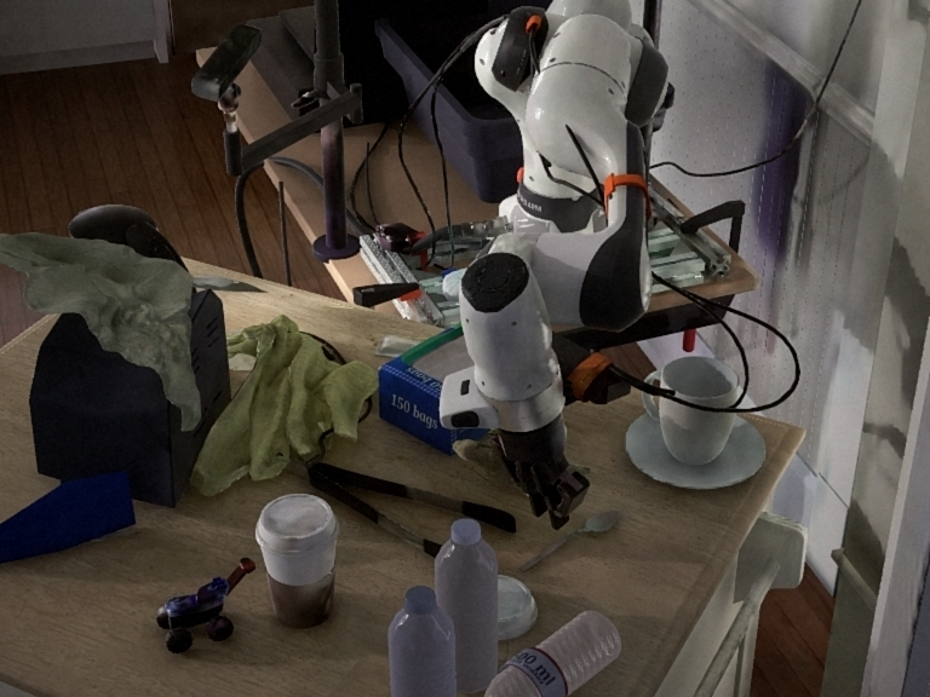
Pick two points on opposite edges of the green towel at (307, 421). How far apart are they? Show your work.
Physical span ≈ 16.0 cm
Edge pixels: (230, 401), (356, 434)
Apparent span = √((356 - 230)² + (434 - 401)²) = 130 px
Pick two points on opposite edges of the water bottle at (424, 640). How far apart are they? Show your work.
Physical span ≈ 6.2 cm
Edge pixels: (388, 642), (455, 640)
Apparent span = √((455 - 388)² + (642 - 640)²) = 67 px
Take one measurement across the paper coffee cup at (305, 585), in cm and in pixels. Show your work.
Physical span ≈ 6.8 cm
Edge pixels: (270, 589), (334, 583)
Apparent span = √((334 - 270)² + (589 - 583)²) = 64 px
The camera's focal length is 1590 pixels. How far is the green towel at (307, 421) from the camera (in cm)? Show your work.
Depth = focal length · physical span / apparent span = 1590 · 16.0 / 130 = 195.7 cm
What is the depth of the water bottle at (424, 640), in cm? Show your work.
Depth = focal length · physical span / apparent span = 1590 · 6.2 / 67 = 147.1 cm
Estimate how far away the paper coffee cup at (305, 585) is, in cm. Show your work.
Depth = focal length · physical span / apparent span = 1590 · 6.8 / 64 = 168.9 cm
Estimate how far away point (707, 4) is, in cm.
323.1
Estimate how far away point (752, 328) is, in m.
3.320
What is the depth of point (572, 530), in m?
1.854
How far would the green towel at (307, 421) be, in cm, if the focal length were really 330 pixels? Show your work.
Depth = focal length · physical span / apparent span = 330 · 16.0 / 130 = 40.6 cm
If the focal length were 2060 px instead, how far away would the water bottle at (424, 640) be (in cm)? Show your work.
Depth = focal length · physical span / apparent span = 2060 · 6.2 / 67 = 190.6 cm
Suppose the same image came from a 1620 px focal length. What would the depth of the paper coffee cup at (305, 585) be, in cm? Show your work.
Depth = focal length · physical span / apparent span = 1620 · 6.8 / 64 = 172.1 cm
